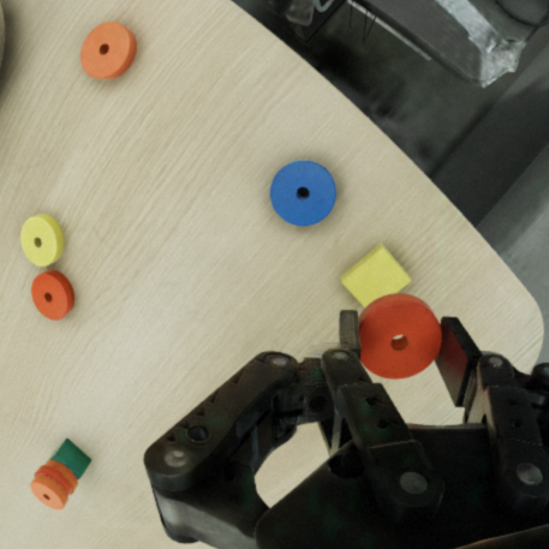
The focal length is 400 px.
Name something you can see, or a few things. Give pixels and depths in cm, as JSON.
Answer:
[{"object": "orange ring", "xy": [97, 61], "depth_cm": 20.8}, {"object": "red-orange ring", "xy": [413, 320], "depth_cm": 15.1}, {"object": "blue disc", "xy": [294, 174], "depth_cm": 21.6}]

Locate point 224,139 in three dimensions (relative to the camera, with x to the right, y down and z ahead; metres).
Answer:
(-0.031, -0.078, 0.225)

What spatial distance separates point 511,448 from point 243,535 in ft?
0.192

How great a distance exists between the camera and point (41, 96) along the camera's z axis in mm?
229

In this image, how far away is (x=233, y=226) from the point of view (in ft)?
0.792

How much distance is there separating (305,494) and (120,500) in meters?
0.374

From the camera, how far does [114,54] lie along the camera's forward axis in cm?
20.6

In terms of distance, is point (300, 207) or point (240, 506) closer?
point (240, 506)

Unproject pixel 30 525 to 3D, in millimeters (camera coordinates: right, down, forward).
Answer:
(-352, 336, 414)

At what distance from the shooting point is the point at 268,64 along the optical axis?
20.8 centimetres

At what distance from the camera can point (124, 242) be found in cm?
25.5

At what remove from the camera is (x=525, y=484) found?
0.195 feet

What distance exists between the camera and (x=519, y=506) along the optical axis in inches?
2.29

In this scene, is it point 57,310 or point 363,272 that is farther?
point 57,310

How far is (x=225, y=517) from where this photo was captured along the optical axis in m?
0.071

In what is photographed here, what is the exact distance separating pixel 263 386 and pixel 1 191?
0.272m

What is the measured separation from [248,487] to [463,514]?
45 millimetres

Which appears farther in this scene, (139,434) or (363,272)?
(139,434)
